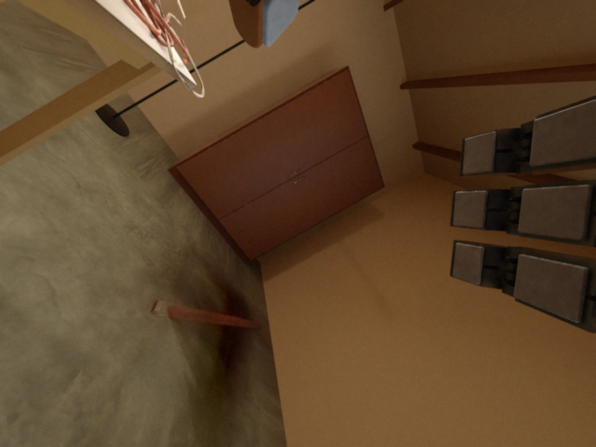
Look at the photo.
The spot at pixel (576, 311) or the white cord at (167, 16), which one's closer?
=> The spot at pixel (576, 311)
How far does the camera sit from the spot at pixel (373, 436)? Answer in metres. Roughly is fine.
=> 1.4 m
I want to know how far the spot at pixel (378, 445) is from the camera. Answer in metres. Roughly is fine.
=> 1.3 m
depth of the spot at pixel (386, 400)
Answer in metres. Roughly is fine.
=> 1.5 m
